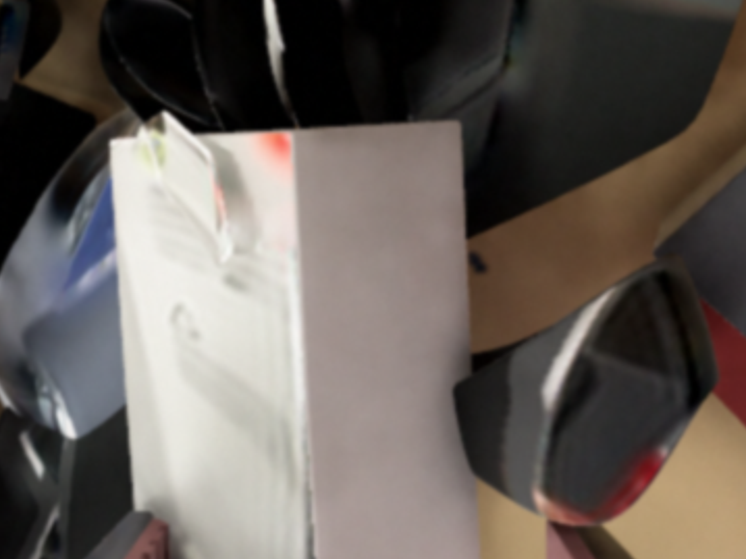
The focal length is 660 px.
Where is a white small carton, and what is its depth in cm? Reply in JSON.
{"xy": [348, 478], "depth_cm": 8.2}
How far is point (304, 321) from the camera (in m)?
0.077
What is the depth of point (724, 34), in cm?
10.0
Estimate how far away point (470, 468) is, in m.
0.101
